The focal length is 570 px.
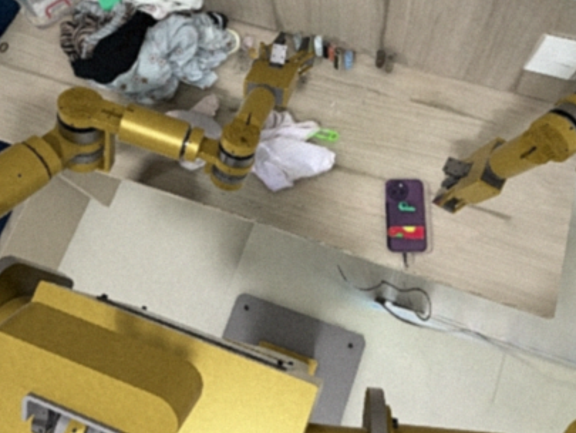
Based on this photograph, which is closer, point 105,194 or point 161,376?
point 161,376

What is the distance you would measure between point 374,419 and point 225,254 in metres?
1.433

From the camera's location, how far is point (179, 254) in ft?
6.477

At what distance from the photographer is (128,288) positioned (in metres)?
1.959

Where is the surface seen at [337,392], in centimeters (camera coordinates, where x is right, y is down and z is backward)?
(15.3, 54.5, -178.2)

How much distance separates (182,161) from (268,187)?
0.648 ft

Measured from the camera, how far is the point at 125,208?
203.5 cm

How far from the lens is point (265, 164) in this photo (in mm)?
1178

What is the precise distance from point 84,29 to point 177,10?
8.71 inches

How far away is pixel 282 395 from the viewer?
1.774ft

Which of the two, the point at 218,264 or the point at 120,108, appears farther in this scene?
the point at 218,264

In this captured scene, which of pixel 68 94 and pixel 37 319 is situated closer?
pixel 37 319

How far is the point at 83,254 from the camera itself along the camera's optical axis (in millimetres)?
2005

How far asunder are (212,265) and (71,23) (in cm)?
93.3

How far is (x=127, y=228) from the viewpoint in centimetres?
201.5

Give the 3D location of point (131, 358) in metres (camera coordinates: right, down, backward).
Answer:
(-0.110, 0.099, -0.398)

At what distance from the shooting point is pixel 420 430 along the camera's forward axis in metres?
0.594

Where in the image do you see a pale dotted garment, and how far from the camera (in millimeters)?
[289, 137], 1184 millimeters
